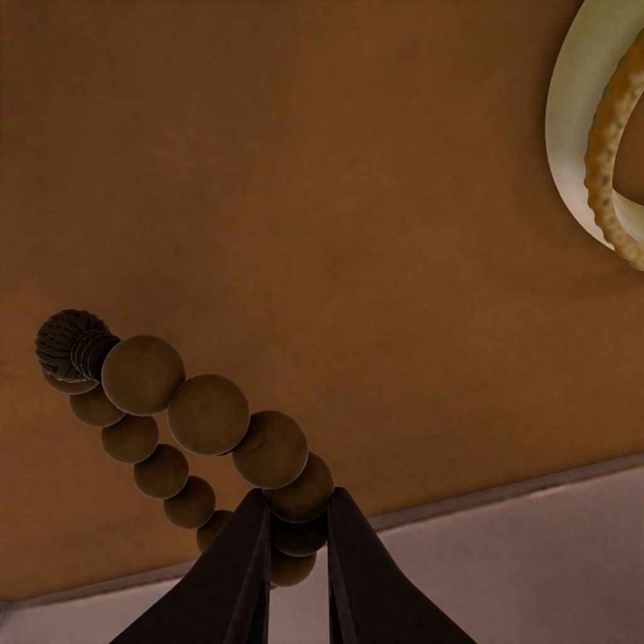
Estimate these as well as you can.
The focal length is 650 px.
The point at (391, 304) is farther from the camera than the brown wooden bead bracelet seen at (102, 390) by 3.6 centimeters.
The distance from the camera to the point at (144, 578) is 25.5 centimeters.
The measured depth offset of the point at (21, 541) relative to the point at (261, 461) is 14.2 centimeters.
